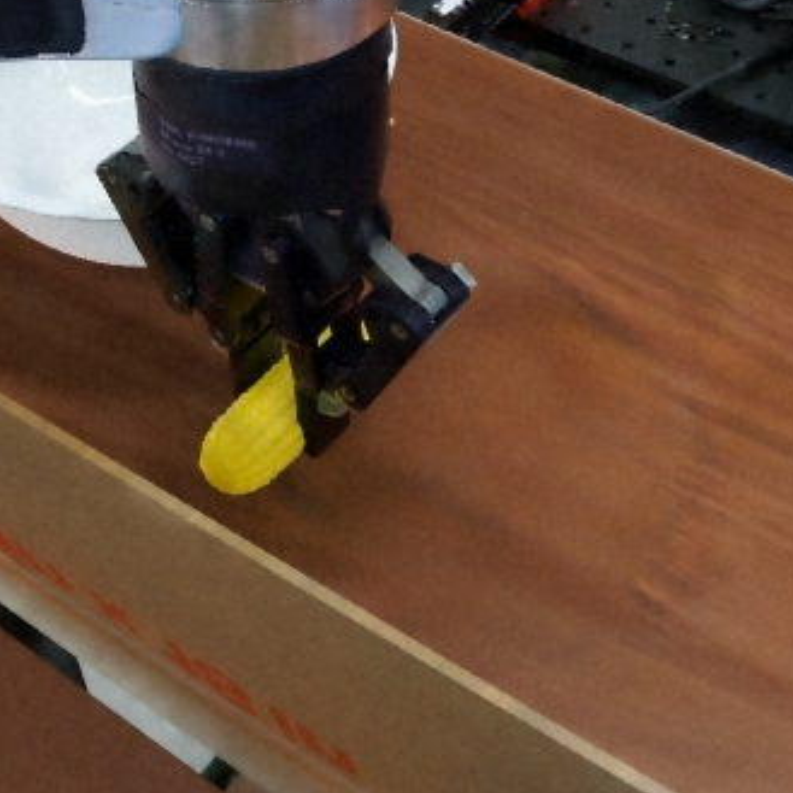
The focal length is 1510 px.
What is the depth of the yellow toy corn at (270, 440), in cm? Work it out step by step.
True span ≈ 2.9 cm
Edges: (233, 403), (291, 461)
Apparent span = √((291 − 233)² + (461 − 403)²) = 82 px
Distance = focal length × true span / apparent span = 1510 × 2.9 / 82 = 53.4 cm
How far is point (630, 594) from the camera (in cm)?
54.6
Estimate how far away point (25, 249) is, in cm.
65.2
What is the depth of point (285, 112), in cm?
40.4
